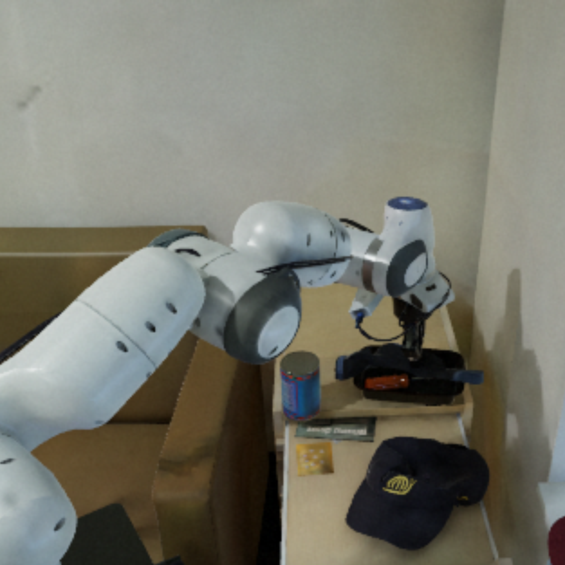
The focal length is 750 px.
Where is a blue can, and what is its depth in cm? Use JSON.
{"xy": [298, 396], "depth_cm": 140.9}
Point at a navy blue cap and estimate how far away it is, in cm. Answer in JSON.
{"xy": [419, 470], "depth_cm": 137.6}
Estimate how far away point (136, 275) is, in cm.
77.8
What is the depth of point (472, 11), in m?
1.62
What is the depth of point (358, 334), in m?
1.69
